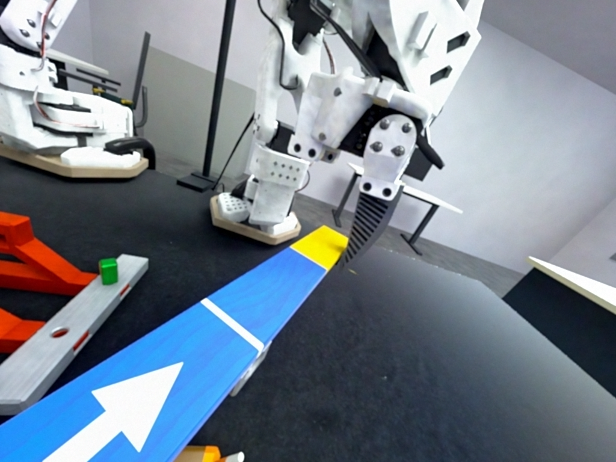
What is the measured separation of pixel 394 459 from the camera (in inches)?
4.56

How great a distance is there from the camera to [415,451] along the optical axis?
0.12 meters

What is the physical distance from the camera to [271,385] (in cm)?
12.7

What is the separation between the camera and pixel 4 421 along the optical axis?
8.2 cm

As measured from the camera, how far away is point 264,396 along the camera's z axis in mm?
120

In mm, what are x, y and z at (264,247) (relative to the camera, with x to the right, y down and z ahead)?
(-54, 21, 256)

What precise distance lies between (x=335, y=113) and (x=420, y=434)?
0.659ft

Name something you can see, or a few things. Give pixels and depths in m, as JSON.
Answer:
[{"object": "plank", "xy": [123, 405], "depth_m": 0.042}, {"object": "green peg", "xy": [110, 275], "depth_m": 0.130}, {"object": "bar", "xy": [33, 369], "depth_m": 0.089}]

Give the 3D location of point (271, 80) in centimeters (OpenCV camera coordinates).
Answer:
(-3.2, -13.3, 17.9)

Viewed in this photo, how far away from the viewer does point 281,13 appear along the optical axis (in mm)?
182

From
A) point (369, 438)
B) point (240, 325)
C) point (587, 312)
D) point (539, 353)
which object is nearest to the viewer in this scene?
point (240, 325)

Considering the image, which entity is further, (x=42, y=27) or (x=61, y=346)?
(x=42, y=27)

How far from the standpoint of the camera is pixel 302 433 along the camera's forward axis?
0.366 feet

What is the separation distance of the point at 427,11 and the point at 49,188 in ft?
1.12

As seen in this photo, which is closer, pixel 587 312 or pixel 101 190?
pixel 101 190

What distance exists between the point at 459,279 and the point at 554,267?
3.471ft

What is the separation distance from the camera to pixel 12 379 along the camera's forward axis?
0.09 metres

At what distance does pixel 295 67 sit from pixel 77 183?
0.905ft
